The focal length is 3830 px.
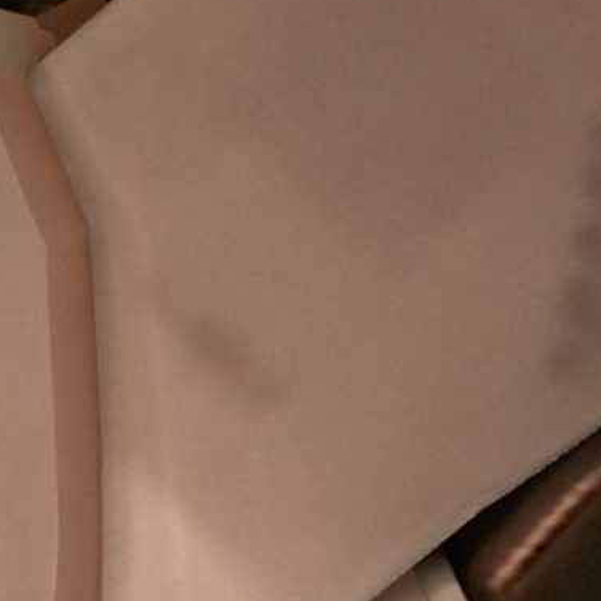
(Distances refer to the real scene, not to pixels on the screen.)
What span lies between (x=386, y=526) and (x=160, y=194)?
5.3 cm

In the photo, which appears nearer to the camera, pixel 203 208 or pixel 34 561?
pixel 34 561

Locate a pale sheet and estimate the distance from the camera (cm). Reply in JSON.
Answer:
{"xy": [328, 224], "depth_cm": 46.9}

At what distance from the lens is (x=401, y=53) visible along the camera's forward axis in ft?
1.576

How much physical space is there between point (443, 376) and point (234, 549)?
0.035m

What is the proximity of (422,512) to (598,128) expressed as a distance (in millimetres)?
57

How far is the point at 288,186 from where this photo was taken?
471mm

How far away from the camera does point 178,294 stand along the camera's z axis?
464 mm

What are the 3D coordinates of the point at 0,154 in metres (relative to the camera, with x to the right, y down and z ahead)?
(-0.037, -0.018, 0.470)

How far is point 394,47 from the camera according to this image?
48.1 cm

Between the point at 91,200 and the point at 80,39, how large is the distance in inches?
0.95

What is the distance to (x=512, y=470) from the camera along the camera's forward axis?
0.453 meters

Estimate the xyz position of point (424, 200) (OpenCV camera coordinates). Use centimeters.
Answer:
(1.5, -1.2, 47.1)

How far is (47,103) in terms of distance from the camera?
482mm

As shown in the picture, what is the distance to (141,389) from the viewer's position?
45.7 cm

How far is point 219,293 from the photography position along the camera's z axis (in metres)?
0.464

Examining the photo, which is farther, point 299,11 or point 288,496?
point 299,11

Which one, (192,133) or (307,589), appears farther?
(192,133)
